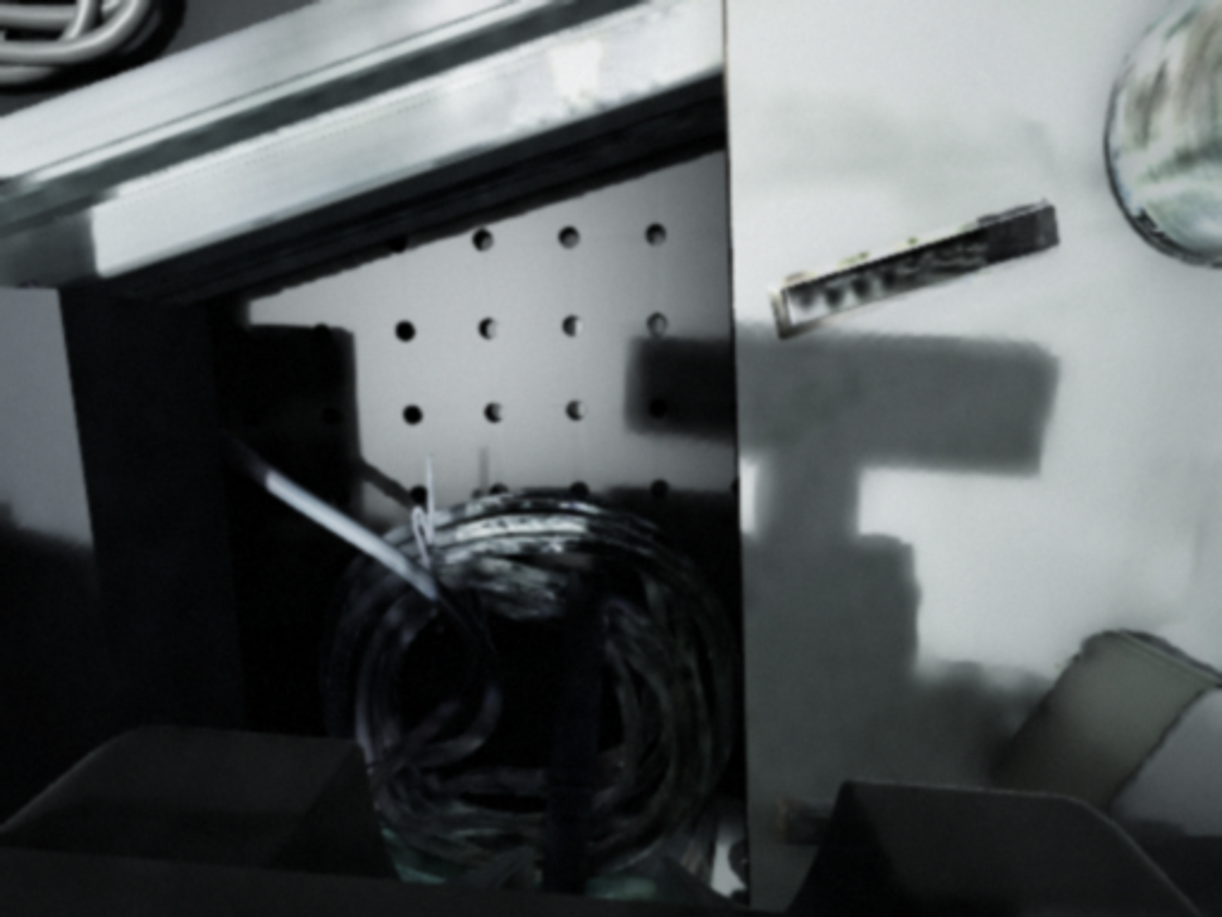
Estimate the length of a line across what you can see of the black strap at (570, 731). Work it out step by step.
Real size ≈ 1.3 cm
Edge pixels: (553, 730), (599, 734)
Size in the image = √((599 − 553)² + (734 − 730)²) = 46 px
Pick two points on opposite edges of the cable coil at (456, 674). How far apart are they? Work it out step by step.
Real size ≈ 11.5 cm
Edge pixels: (420, 849), (494, 494)
Size in the image = √((494 − 420)² + (849 − 494)²) = 363 px
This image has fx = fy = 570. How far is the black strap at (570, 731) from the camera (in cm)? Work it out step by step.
Depth = focal length × real size / size in the image = 570 × 1.3 / 46 = 16.1 cm
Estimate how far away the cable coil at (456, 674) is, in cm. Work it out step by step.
Depth = focal length × real size / size in the image = 570 × 11.5 / 363 = 18.1 cm
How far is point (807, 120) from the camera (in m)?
0.116
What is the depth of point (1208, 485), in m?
0.133
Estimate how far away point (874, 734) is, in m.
0.141
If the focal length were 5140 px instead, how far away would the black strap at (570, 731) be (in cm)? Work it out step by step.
Depth = focal length × real size / size in the image = 5140 × 1.3 / 46 = 145.3 cm
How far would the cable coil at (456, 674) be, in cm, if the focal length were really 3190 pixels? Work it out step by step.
Depth = focal length × real size / size in the image = 3190 × 11.5 / 363 = 101.1 cm
